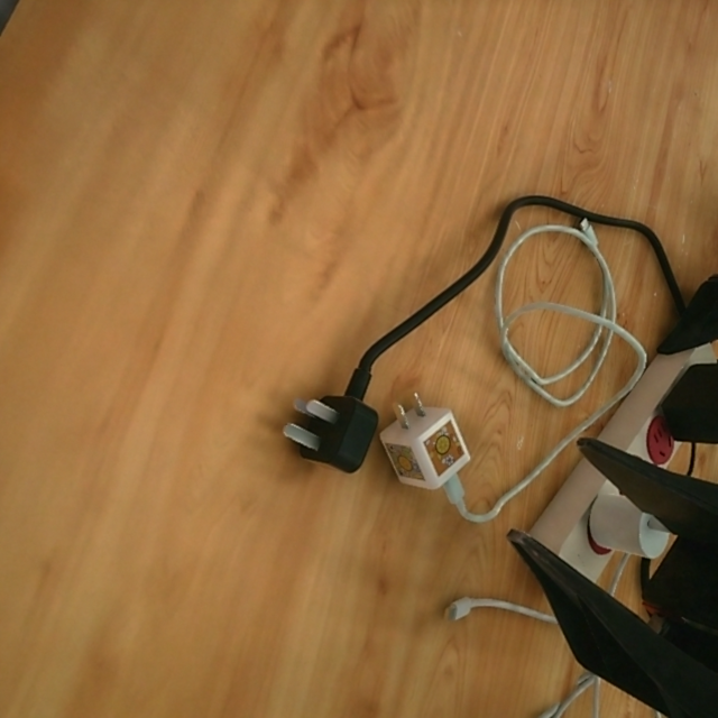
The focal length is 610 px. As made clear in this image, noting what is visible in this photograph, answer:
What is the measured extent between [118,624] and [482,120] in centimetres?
35.1

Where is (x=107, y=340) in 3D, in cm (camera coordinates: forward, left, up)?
(26.0, 10.7, 0.8)

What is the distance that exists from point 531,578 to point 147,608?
0.846ft

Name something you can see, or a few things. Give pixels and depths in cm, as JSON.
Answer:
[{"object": "black plug", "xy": [347, 431], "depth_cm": 28.6}, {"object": "thick black cable", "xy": [432, 306], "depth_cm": 32.5}, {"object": "white square plug", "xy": [423, 457], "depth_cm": 31.9}]

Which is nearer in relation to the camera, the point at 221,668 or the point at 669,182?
the point at 221,668

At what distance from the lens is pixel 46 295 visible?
0.247 m

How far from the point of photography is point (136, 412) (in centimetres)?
26.7

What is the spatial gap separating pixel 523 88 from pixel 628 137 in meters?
0.128

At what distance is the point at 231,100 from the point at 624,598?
44.8 cm

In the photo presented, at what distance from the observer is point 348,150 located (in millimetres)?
335

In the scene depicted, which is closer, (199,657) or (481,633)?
(199,657)

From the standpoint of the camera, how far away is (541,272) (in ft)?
1.401

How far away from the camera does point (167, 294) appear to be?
10.85 inches

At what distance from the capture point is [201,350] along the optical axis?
0.284 metres

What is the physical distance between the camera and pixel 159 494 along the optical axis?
0.891ft

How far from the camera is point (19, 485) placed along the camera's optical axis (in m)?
0.240

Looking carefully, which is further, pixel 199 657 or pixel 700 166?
pixel 700 166

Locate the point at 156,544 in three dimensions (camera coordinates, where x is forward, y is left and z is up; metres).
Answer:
(0.270, 0.089, -0.082)
